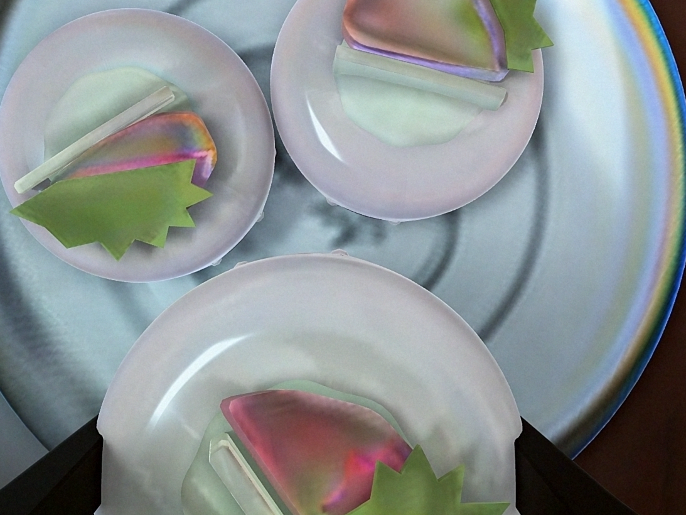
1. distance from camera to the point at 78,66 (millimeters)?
around 139 mm
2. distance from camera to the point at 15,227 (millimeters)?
around 171 mm
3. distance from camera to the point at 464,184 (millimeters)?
around 146 mm
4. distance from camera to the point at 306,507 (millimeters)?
around 73 mm
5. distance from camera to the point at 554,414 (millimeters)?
around 169 mm
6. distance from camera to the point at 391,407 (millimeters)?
around 84 mm
